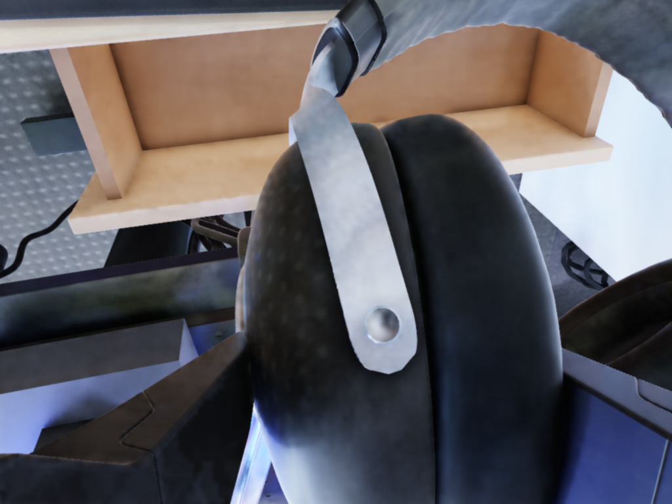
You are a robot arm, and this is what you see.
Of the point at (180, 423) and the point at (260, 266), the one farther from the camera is the point at (260, 266).
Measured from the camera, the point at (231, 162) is 36.6 centimeters away.
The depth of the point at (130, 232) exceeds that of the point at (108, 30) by 31.1 centimeters.
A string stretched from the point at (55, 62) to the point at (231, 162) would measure 13.1 centimeters.
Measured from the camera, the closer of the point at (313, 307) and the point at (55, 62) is the point at (313, 307).
